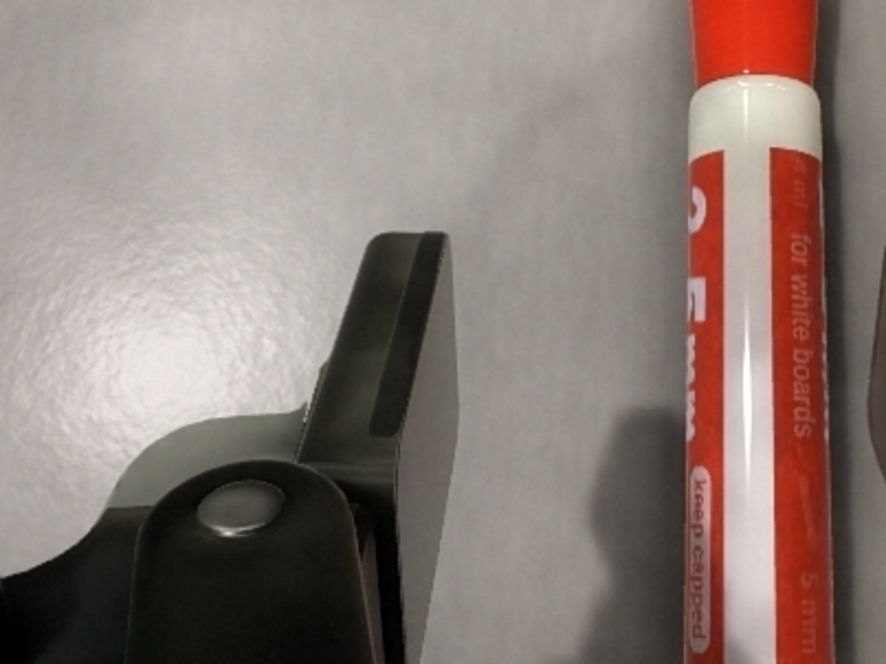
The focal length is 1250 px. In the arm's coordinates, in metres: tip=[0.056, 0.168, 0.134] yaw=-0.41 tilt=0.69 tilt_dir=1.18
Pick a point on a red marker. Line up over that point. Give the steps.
Red marker: pixel (777, 271)
Going straight down, the gripper lands at: (646, 389)
Offset right in the image ~ 0.015 m
Offset up in the image ~ 0.012 m
Image right, in the arm's axes = (cos(yaw), sin(yaw)) = (cos(-0.41), sin(-0.41)) = (0.917, -0.399)
Image up, in the arm's axes = (-sin(yaw), cos(yaw)) = (0.399, 0.917)
Move = offset right * image right + offset up * image up = 0.015 * (0.917, -0.399) + 0.012 * (0.399, 0.917) = (0.019, 0.005) m
New position = tip + move = (0.056, 0.168) + (0.019, 0.005) = (0.075, 0.173) m
Distance to move = sqrt(0.019**2 + 0.005**2) = 0.01965 m
Already lined up (within 0.02 m)? 0.01965 < 0.02, so yes
